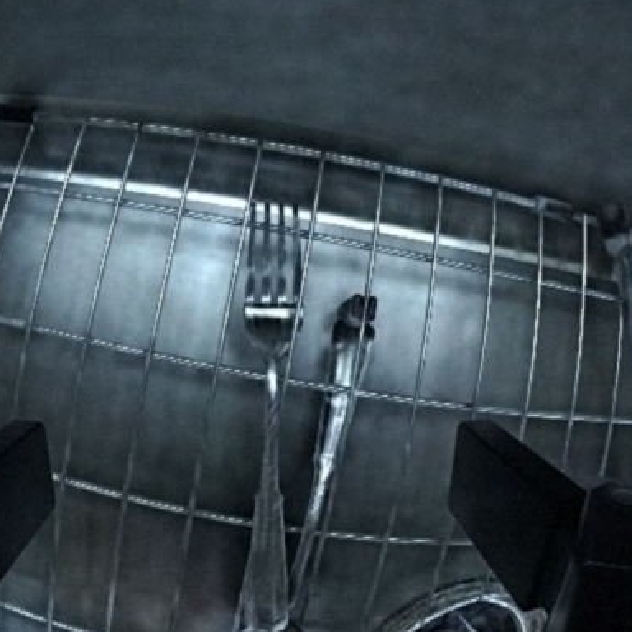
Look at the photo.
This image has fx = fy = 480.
* **wrist frame vert delta from the tool axis to the steel fork at (272,593):** down: 0.09 m
* **tip-to-sink grid at (357,306) offset:** right: 0.04 m, up: 0.02 m, forward: 0.08 m
* **offset from gripper axis to point (603,129):** right: 0.14 m, up: 0.09 m
* **point (603,129) observed depth:** 0.15 m
